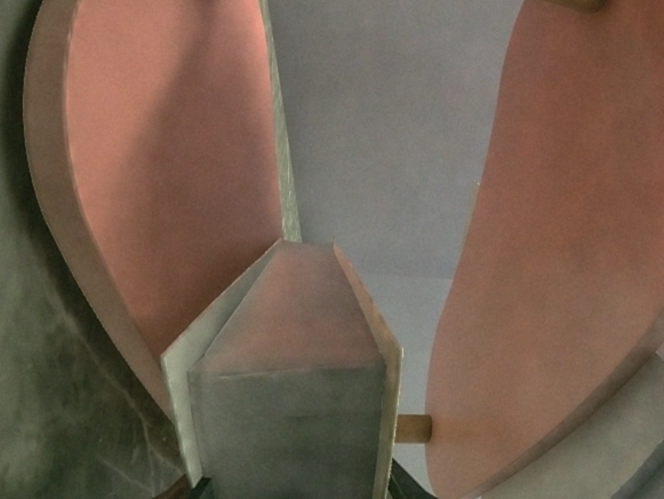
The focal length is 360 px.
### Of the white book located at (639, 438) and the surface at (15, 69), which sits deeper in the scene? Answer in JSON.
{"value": "white book located at (639, 438)"}

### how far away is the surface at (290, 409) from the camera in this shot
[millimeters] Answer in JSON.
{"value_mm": 69}

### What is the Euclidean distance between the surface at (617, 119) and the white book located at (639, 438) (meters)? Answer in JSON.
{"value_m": 0.110}

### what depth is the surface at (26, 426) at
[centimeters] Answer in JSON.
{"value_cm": 6.8}

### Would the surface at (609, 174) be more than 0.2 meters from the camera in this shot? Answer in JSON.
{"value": false}

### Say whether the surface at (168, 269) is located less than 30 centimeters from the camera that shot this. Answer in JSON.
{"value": true}

